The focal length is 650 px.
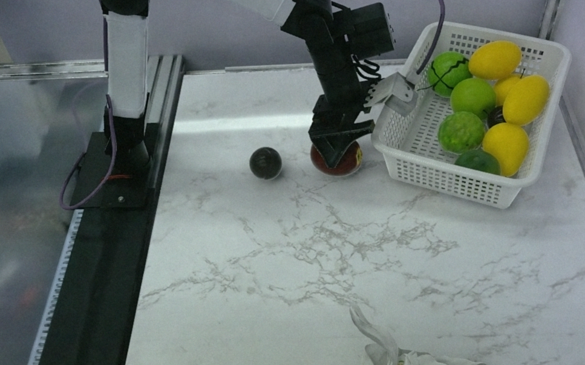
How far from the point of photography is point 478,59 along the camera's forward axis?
1.12 metres

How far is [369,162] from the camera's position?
112.5 cm

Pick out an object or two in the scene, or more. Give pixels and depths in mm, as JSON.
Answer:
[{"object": "long yellow fake fruit", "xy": [527, 106], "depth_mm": 1043}, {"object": "green bumpy fake fruit", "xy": [464, 128], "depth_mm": 1062}]

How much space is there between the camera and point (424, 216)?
3.414 feet

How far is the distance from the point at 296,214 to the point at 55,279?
389 millimetres

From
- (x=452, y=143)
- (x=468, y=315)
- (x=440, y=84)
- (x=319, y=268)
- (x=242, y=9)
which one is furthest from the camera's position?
(x=242, y=9)

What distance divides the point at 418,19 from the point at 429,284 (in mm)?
570

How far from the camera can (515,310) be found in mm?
923

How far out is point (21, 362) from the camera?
0.92m

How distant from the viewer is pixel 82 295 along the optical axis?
98.3cm

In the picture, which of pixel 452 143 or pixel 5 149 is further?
pixel 5 149

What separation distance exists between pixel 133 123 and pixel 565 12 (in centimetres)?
80.8

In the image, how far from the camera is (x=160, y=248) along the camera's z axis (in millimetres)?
1037

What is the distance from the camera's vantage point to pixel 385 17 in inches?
35.77

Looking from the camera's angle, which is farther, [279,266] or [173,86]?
[173,86]

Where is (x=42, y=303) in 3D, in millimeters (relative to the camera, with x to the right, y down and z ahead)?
(-378, 183, 985)

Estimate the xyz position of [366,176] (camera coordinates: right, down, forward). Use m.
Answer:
(0.126, -0.011, 1.105)

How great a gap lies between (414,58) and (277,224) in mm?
377
